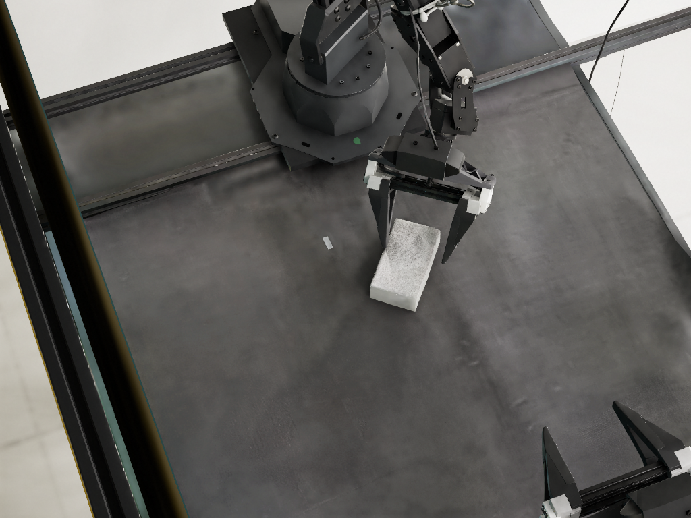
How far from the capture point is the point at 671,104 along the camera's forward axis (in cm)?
290.5

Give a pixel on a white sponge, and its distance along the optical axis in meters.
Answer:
[414, 266], 1.813 meters

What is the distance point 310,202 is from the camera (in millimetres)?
1894

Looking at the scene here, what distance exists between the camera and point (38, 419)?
8.362 feet

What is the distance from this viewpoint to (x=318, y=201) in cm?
189.6

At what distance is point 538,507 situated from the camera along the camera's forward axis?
1.68m

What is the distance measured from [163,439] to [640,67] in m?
1.56

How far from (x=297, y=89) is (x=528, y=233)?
13.22 inches

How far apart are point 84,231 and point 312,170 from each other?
1089 millimetres

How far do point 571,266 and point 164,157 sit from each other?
533mm

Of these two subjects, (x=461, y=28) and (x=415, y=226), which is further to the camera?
(x=461, y=28)

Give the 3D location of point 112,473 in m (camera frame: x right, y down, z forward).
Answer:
(-0.111, 0.102, 0.721)

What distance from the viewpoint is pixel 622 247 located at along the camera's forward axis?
6.117 feet

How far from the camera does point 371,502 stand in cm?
168.5

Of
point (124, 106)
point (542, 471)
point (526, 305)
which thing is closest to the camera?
point (542, 471)

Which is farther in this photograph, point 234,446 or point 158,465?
point 234,446

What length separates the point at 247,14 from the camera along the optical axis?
6.647ft

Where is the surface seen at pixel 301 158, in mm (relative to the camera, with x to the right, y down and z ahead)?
(-55, -126, 1902)
